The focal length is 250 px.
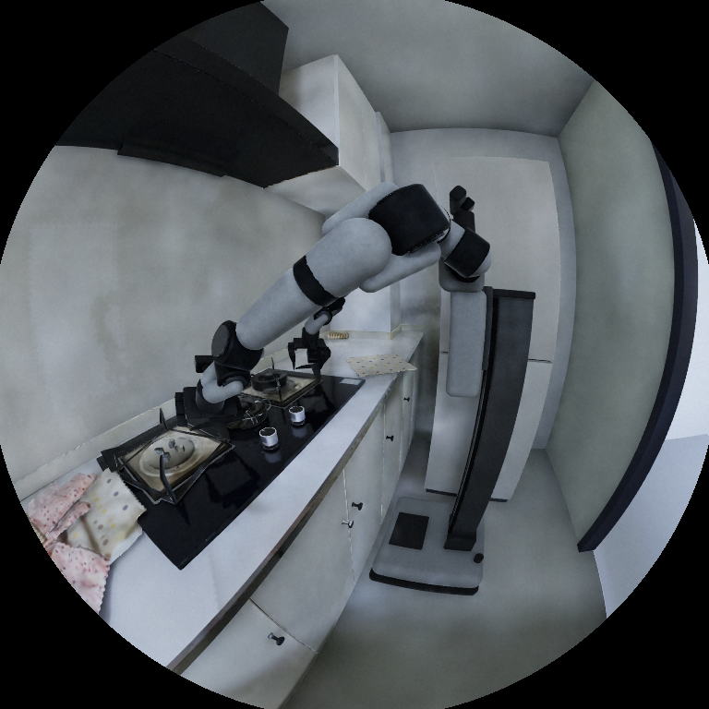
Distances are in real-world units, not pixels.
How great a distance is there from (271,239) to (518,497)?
2.011m

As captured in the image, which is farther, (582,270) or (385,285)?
(582,270)

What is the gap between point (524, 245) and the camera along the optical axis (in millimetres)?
832

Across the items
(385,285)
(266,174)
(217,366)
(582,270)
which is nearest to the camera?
(385,285)

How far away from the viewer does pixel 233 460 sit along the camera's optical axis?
439 millimetres

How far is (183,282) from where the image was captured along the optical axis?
0.642 m

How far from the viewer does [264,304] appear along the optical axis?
10.93 inches

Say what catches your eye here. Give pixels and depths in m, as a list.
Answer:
- black gas hob [198, 529]: 0.263 m
- pan stand [218, 427]: 0.483 m
- cream polka dot cloth [114, 505]: 0.246 m
- cupboard door [406, 385]: 1.272 m

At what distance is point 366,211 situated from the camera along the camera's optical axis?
24.3 cm

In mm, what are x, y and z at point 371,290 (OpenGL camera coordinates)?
(18, 69, -264)

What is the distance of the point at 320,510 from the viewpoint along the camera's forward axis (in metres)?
0.427

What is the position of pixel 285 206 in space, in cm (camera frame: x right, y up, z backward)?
(-34.0, 73.2, -106.6)

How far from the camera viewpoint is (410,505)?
1088 mm

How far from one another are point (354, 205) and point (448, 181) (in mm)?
986

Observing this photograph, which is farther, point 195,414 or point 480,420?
point 480,420

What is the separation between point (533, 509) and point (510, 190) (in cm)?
171.9

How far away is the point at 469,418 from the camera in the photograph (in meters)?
1.142

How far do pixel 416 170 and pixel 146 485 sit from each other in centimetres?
206.6
